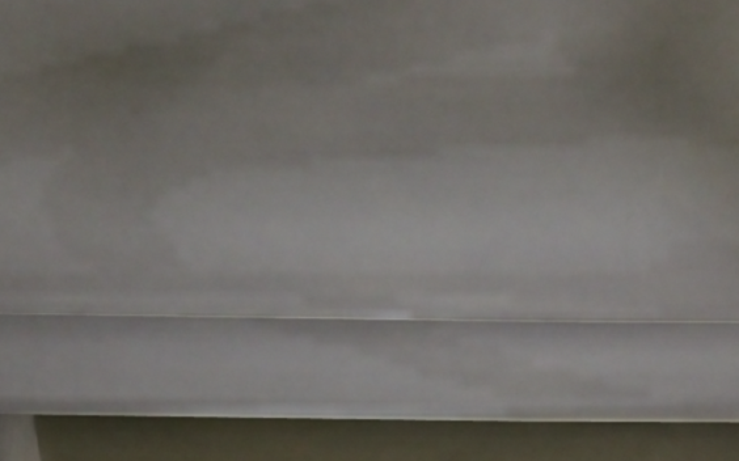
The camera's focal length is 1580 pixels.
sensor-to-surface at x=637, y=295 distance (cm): 9.8
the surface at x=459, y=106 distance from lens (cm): 9.3
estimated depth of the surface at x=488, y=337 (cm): 10.3
